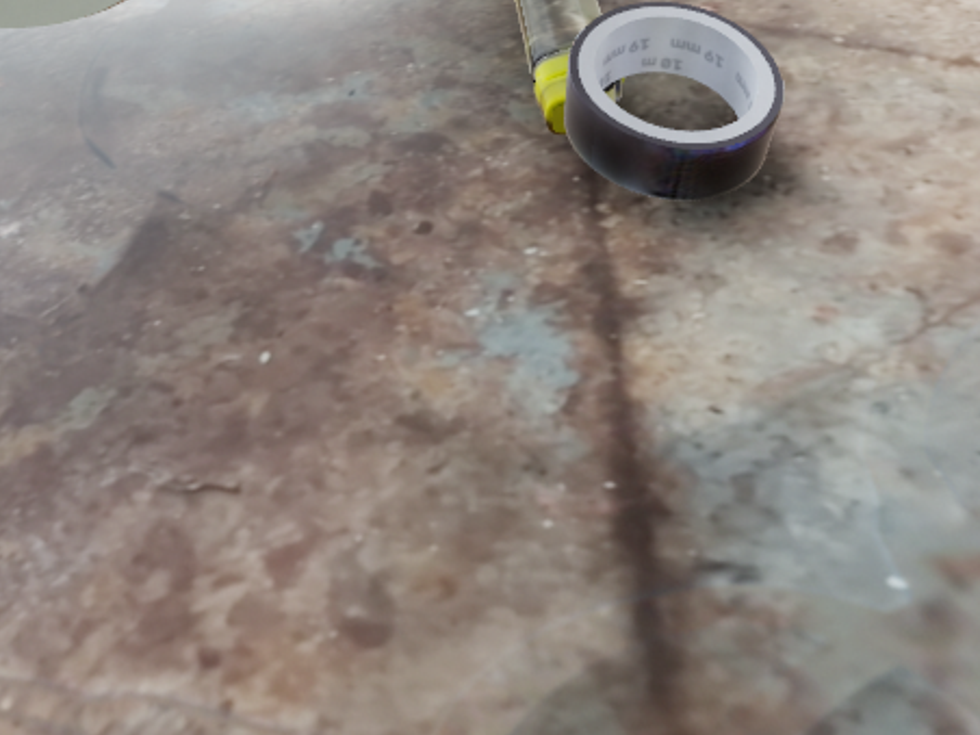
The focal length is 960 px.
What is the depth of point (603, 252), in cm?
23.4
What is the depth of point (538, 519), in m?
0.185
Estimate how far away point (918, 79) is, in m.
0.274
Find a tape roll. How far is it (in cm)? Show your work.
Pixel: (755, 102)
Opposite edges: (568, 66), (771, 134)
Apparent span = √((771 − 568)² + (134 − 66)²) = 214 px
True span ≈ 5.2 cm
Distance from the camera = focal length × true span / apparent span = 960 × 5.2 / 214 = 23.3 cm
